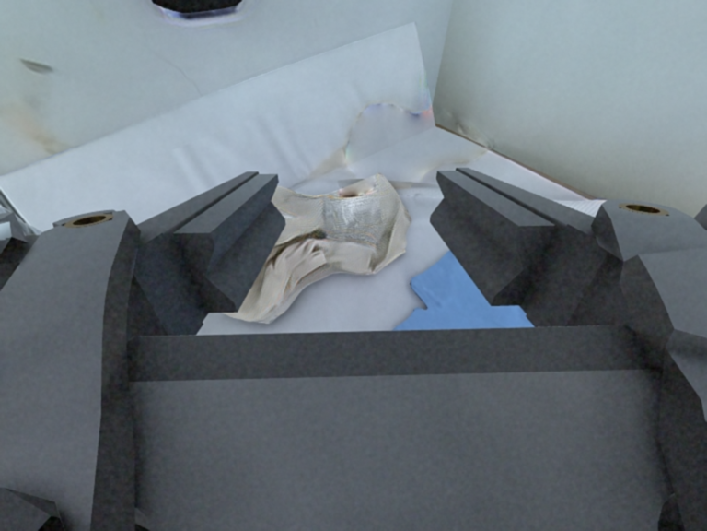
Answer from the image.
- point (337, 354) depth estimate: 23 mm
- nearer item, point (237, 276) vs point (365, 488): point (365, 488)
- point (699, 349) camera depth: 18 mm
